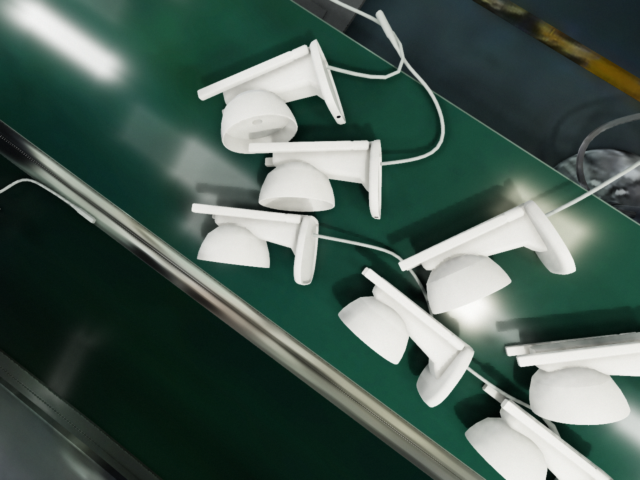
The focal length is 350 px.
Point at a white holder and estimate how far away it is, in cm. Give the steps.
Position in the image: (553, 393)
Edge pixels: (572, 339), (581, 424)
Apparent size = √((581 − 572)² + (424 − 339)²) = 85 px
Actual size ≈ 9.0 cm
Distance = focal length × actual size / apparent size = 350 × 9.0 / 85 = 37.1 cm
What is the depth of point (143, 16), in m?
0.471
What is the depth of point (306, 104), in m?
0.443
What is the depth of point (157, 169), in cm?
50.1
